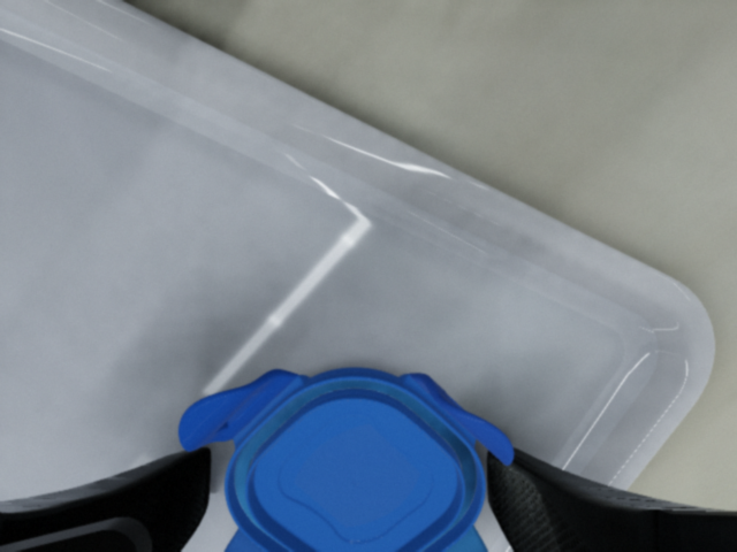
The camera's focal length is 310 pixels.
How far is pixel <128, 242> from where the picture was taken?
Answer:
Approximately 3.7 inches
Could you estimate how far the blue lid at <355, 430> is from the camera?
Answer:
Approximately 4.1 inches
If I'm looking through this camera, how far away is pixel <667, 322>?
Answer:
Approximately 3.6 inches
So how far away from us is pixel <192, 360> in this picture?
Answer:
Approximately 4.0 inches
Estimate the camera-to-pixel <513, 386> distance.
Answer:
Approximately 4.1 inches
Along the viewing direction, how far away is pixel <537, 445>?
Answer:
Approximately 4.3 inches
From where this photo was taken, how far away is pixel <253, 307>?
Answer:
Approximately 3.9 inches
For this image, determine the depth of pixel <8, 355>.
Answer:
Approximately 4.0 inches
